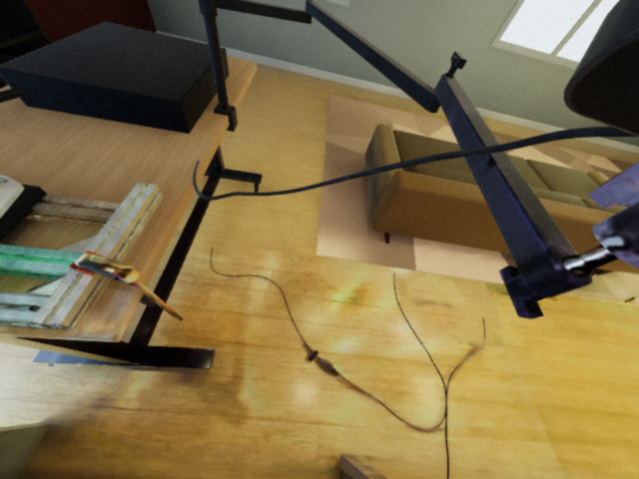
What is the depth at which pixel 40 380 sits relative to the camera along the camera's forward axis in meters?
0.86

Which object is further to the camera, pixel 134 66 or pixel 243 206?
pixel 243 206

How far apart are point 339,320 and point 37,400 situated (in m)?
1.25

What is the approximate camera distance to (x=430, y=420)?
1009 mm

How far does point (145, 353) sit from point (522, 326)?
2.04 m

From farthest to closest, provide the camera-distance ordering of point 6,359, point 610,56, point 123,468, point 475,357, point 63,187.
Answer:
point 475,357, point 6,359, point 123,468, point 63,187, point 610,56

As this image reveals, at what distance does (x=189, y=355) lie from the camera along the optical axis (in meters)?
0.88

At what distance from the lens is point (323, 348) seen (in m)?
1.10

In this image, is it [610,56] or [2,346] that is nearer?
[610,56]

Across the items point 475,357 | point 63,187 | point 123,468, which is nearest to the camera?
point 63,187

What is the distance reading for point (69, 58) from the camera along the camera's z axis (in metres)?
0.61

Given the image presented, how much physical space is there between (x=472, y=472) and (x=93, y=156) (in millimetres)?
1745

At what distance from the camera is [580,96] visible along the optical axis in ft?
0.23

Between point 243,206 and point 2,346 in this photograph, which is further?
point 243,206

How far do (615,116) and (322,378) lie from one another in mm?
1187

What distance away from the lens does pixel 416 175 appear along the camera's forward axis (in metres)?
1.24

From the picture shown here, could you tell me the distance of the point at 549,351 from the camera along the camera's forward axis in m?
1.31

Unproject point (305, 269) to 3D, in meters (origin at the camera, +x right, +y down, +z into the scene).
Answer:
(-0.089, 0.186, 1.339)

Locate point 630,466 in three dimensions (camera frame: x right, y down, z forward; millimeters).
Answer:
(1486, 1085, 1044)

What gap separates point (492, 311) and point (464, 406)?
63.2 cm

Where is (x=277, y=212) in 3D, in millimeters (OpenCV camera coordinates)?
(-304, -196, 1564)

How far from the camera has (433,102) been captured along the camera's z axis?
33.4cm

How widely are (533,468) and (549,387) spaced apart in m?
0.43
